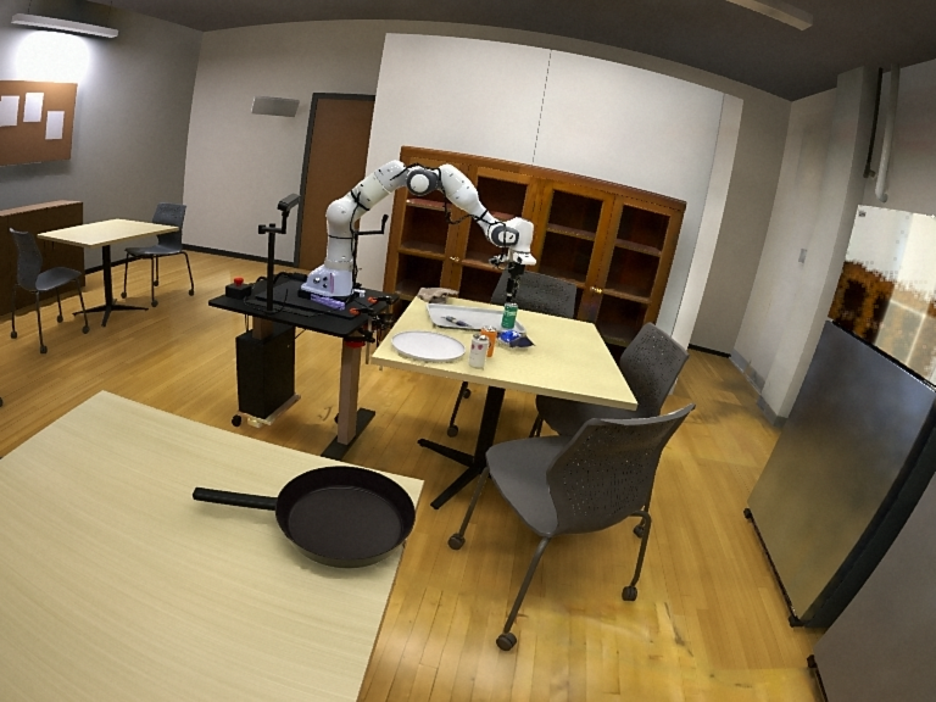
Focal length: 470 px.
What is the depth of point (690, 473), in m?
2.446
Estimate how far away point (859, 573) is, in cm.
122.2
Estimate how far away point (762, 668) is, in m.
1.214
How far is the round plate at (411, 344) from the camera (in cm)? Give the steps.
Actual span ~ 26.5 cm
Edge pixels: (391, 341), (465, 351)
Apparent span = sqrt((465 - 391)**2 + (351 - 341)**2) = 75 px
Distance = focal length * actual span / apparent span = 470 * 26.5 / 75 = 166.1 cm
